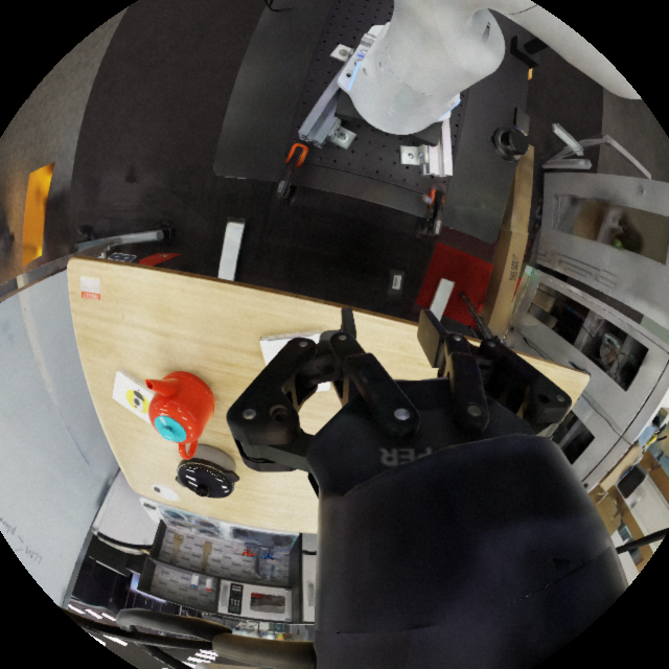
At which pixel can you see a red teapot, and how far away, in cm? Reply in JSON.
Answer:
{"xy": [182, 405], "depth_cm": 33.7}

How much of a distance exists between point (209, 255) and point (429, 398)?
4.282 feet

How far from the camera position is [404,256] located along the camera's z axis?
122.0 cm

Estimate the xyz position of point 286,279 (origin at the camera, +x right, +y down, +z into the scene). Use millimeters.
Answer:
(-227, -262, 1243)

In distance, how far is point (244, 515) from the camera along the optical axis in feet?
2.059

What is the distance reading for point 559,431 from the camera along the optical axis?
1083 millimetres

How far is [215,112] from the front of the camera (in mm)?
832

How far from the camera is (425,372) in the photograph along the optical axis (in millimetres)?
422

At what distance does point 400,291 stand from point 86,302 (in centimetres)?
122.2

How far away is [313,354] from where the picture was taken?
0.119m

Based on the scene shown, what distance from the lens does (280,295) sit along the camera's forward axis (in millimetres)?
350

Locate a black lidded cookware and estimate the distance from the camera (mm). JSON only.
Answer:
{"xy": [199, 479], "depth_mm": 419}

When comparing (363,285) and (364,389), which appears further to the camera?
(363,285)

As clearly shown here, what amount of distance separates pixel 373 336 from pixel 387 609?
1.202 ft

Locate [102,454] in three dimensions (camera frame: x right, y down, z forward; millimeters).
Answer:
(-1170, 605, 892)

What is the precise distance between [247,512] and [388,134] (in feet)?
3.149

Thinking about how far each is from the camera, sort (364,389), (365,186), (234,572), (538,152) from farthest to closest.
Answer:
(538,152) → (234,572) → (365,186) → (364,389)

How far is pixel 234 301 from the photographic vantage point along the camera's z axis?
349 millimetres

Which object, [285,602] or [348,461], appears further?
[285,602]
